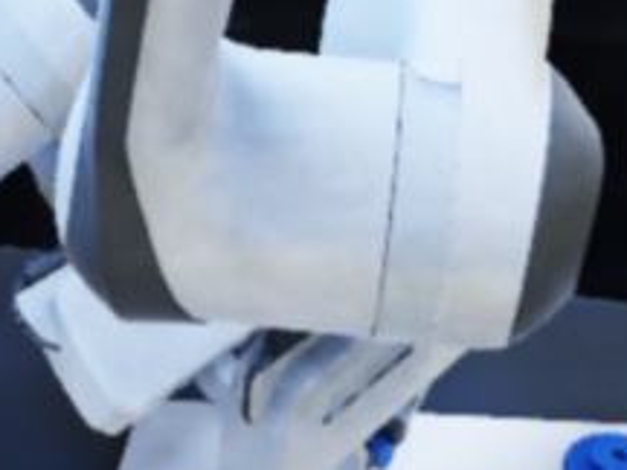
(1) Is the camera closer to the point at (178, 132) than to the point at (15, 398)? Return a boolean.
Solution: True
(2) Tell me the distance from the camera to the point at (33, 355). (in cm) Round it.
Solution: ~89 cm.
(3) How much distance separates the camera from the point at (91, 143)? (in cm) Round it.
Solution: ~39 cm.
